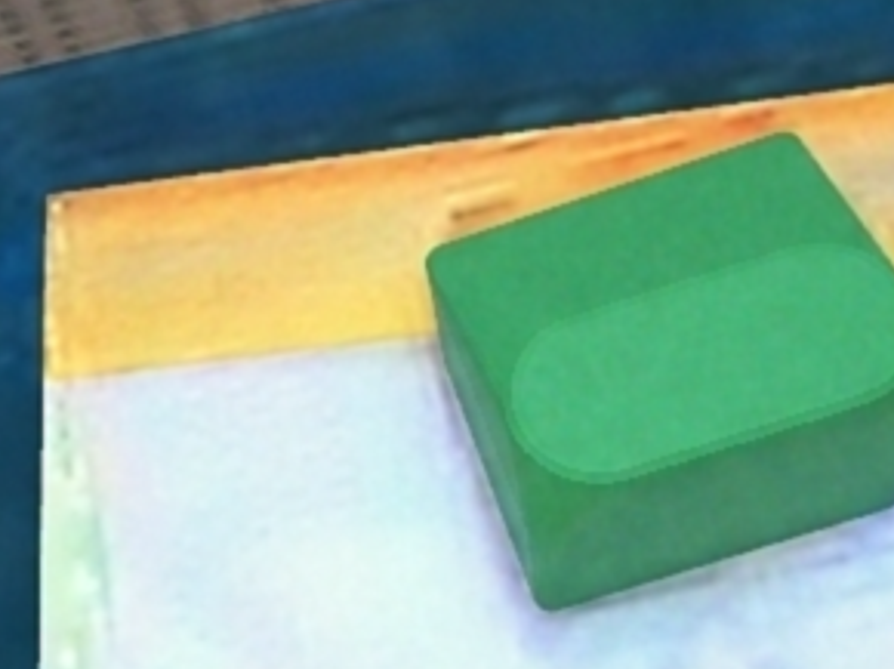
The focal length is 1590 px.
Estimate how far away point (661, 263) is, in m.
0.236
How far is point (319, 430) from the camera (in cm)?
29.3
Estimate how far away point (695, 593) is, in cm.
27.0
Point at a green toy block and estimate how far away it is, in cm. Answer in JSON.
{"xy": [673, 423], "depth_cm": 22.0}
